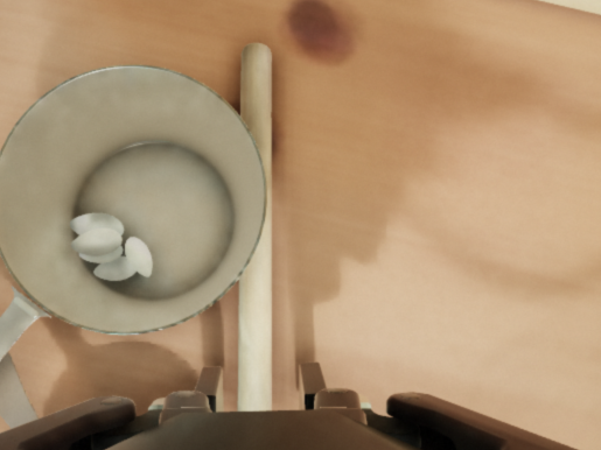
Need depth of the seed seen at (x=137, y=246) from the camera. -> 0.199 meters.
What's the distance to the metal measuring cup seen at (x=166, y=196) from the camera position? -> Somewhere near 0.208 meters.
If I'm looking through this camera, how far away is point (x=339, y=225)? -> Close to 0.213 meters.
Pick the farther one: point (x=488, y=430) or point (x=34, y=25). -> That's point (x=34, y=25).
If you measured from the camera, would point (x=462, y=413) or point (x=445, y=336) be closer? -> Point (x=462, y=413) is nearer.
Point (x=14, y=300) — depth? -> Roughly 0.157 meters from the viewpoint.
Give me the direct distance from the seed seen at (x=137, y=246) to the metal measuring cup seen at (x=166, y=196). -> roughly 0.022 meters
